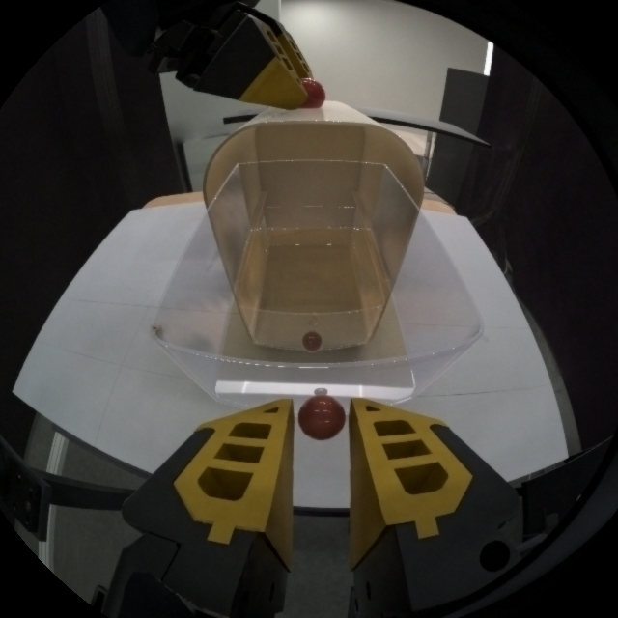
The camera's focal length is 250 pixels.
1. Tell me the distance between the camera and the cream container at pixel [261, 285]. No need to be exact. Tell me briefly.
The cream container at pixel [261, 285] sits about 7 in away.
2. From this vantage point, how far off is the surface at [290, 91]? No need to be exact. Tell me briefly.
Looks like 4 in.
3. Does the surface at [492, 308] lie farther from the camera than the surface at [340, 466]?
yes
4. From this vantage point, how far off is the surface at [115, 280]? No need to be exact. Tell me briefly.
Approximately 13 in.
5. I'd like the distance from the camera to the surface at [515, 426]. No need to be exact. Tell me briefly.
About 8 in.
6. Camera-to-surface at [478, 431] range? No need to be exact. Tell me briefly.
Looks like 8 in.
7. I'd like the distance from the camera to the surface at [151, 454]. No need to be exact. Tell me briefly.
Maybe 7 in.
